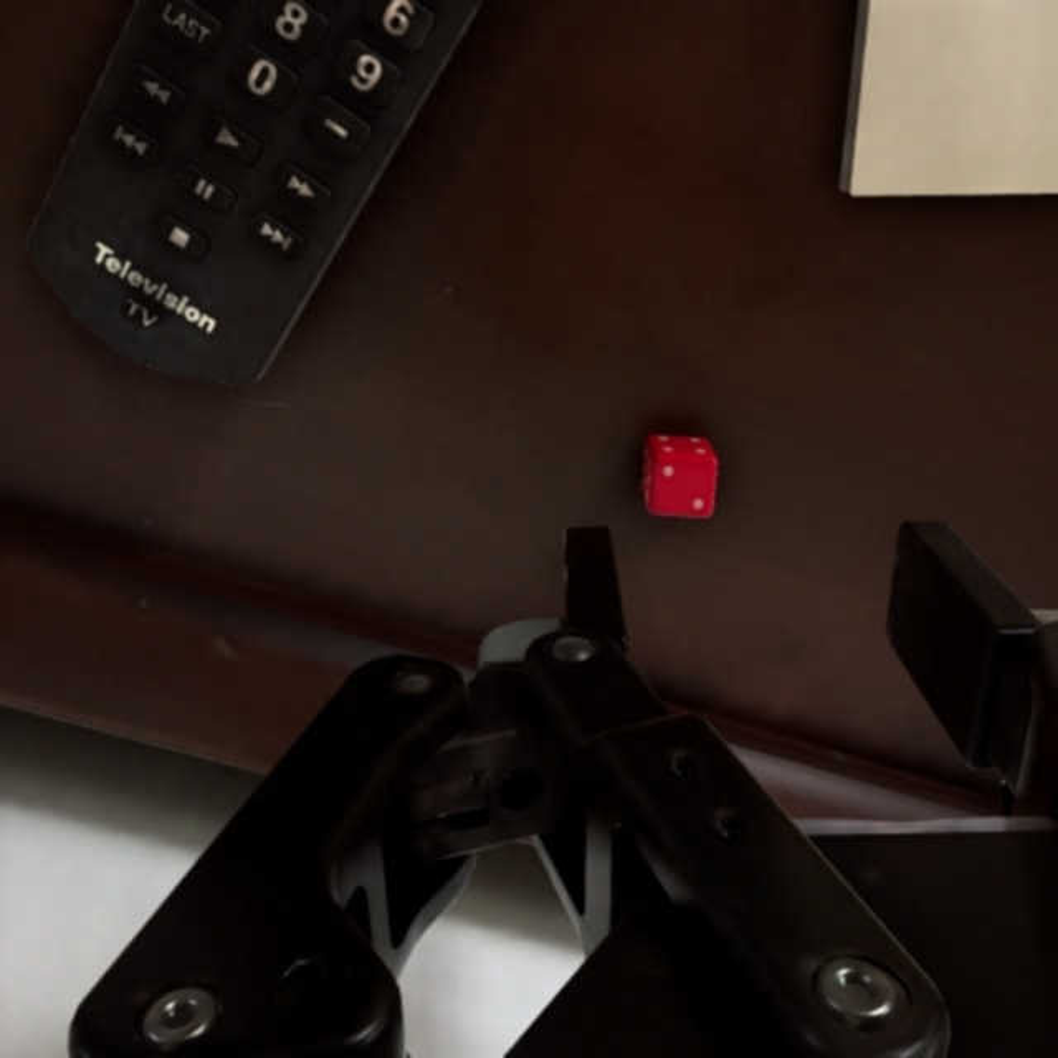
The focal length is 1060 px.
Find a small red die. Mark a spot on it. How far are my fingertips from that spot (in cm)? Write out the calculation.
Where the fingertips would meet: pixel (745, 573), depth ≈ 17.3 cm
Small red die: pixel (690, 481), depth ≈ 22.8 cm
Ahead = object depth - fingertip depth = 22.8 - 17.3 = 5.5 cm
Right of the fingertips ≈ -0.1 cm
Down from the fingertips ≈ -1.7 cm
Total distance = √(ahead² + right² + down²) = √(5.5² + (-0.1)² + (-1.7)²) = 5.8 cm
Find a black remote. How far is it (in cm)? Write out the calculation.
Location: (220, 128)
Edge pixels: (107, 63), (360, 211)
Apparent span = √((360 - 107)² + (211 - 63)²) = 293 px
Actual span ≈ 5.0 cm
Distance from the camera = focal length · actual span / apparent span = 1060 · 5.0 / 293 = 18.1 cm
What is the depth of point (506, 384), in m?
0.23
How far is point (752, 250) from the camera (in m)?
0.22
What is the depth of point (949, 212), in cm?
22.2
